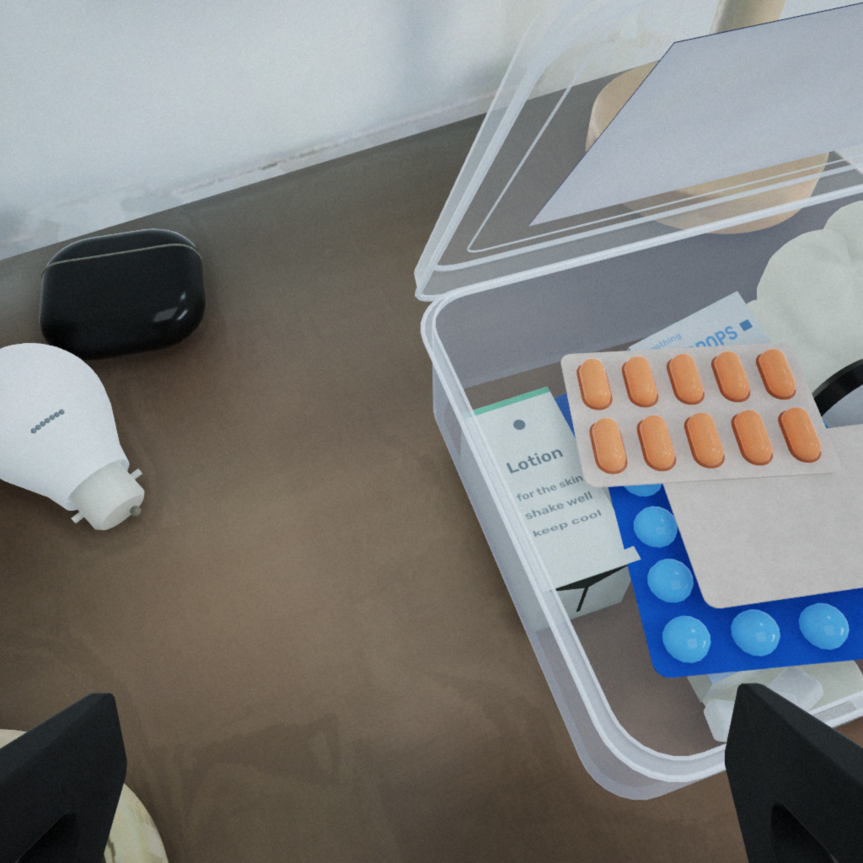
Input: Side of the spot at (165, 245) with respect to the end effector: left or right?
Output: left
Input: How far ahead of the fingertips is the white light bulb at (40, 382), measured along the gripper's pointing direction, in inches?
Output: 6
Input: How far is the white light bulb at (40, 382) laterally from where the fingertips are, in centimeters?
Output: 12 left
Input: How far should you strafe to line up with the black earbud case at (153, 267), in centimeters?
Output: 11 left
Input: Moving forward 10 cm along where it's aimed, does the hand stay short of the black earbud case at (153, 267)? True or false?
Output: true
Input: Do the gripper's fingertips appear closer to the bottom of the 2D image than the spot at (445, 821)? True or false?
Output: false
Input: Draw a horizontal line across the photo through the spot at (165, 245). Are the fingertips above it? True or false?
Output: false
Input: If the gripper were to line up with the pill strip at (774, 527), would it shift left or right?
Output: right
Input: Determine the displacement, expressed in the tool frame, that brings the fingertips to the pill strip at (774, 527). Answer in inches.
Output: 4 right, then 1 down, then 4 forward
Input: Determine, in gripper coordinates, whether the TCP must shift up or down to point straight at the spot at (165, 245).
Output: up
